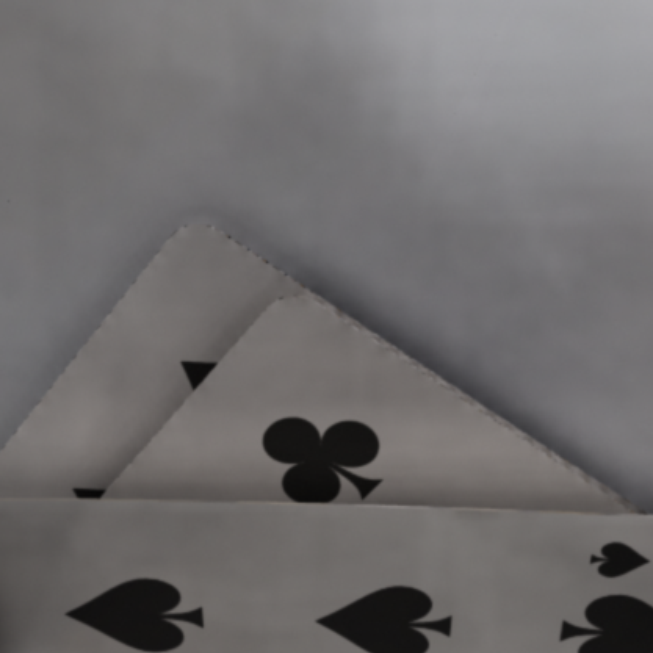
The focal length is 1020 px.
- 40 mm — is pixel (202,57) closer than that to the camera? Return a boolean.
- False
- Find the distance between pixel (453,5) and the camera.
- 89 mm
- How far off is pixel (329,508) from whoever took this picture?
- 101 mm
